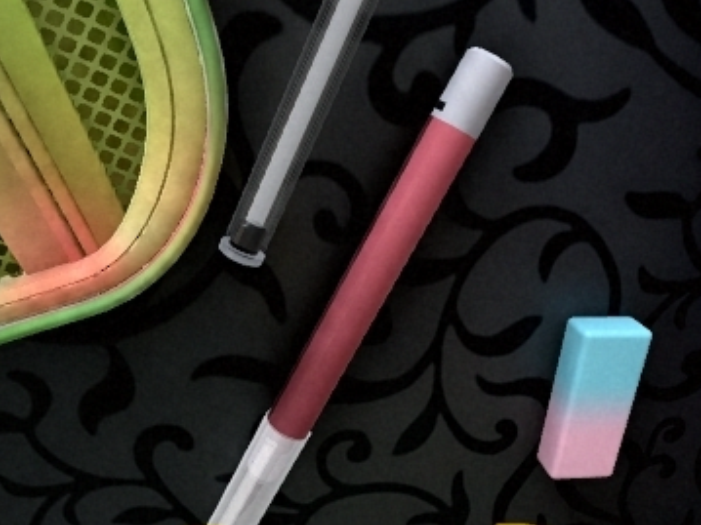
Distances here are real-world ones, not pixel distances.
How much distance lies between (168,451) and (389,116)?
0.105m

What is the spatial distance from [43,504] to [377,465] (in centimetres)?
9.4

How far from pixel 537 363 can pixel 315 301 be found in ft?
0.219

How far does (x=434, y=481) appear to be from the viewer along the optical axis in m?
0.179

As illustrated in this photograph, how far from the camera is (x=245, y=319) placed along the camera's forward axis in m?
0.153

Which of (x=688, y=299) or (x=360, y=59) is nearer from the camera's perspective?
(x=360, y=59)

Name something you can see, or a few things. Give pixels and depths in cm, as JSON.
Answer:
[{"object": "pink pen", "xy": [395, 231], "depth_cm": 13.8}, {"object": "clear pen", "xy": [260, 201], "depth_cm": 13.3}, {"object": "pink blue eraser", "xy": [569, 432], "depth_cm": 16.5}]

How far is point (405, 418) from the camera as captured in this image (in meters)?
0.170

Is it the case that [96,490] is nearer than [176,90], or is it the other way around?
[176,90]

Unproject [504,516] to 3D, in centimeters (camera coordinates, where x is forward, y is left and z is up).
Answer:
(18.7, -4.9, -8.1)

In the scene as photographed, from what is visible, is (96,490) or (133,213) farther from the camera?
(96,490)

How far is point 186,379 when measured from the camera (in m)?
0.156

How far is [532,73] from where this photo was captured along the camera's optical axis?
14.3 cm

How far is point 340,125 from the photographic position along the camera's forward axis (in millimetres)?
141

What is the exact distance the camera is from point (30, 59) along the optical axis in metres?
0.099

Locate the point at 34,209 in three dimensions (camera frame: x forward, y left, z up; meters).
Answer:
(0.108, 0.056, 0.009)

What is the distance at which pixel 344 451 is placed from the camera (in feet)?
0.559
